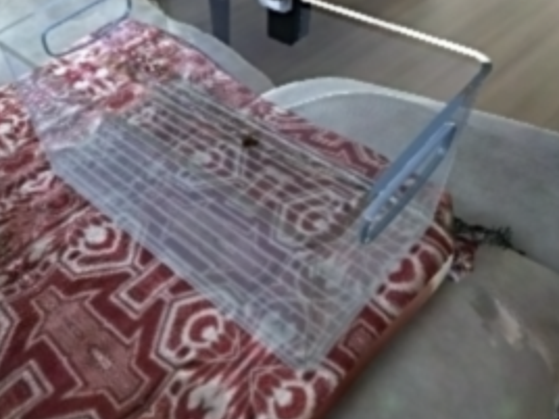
Say how far the beige cushion at x=470, y=407 is from the spot at pixel x=57, y=340. Measured in 3D, the distance from the beige cushion at x=470, y=407 to the spot at pixel x=57, y=340 is 23.4cm.
Which is closest to the camera between the clear tray at x=274, y=159 and the red patterned folded blanket at x=136, y=365? When the clear tray at x=274, y=159 and the red patterned folded blanket at x=136, y=365 are compared by distance to the camera, the closer is the red patterned folded blanket.
Taking depth into account, what's the distance between the red patterned folded blanket at x=136, y=365 and the spot at pixel x=547, y=328? The segment joining the red patterned folded blanket at x=136, y=365 and the spot at pixel x=547, y=328 has a length of 25.8cm.
The beige cushion at x=470, y=407 — depth? The range from the camera to the beige cushion at x=470, y=407 is 33.0cm.
Which is closest to the camera between the spot at pixel x=487, y=88 and the spot at pixel x=547, y=328? Of the spot at pixel x=547, y=328 and the spot at pixel x=487, y=88, the one nearer the lens is the spot at pixel x=547, y=328.
What's the distance from my viewpoint to the spot at pixel x=88, y=344? The picture puts the spot at pixel x=88, y=344 at a depth of 29.9cm.
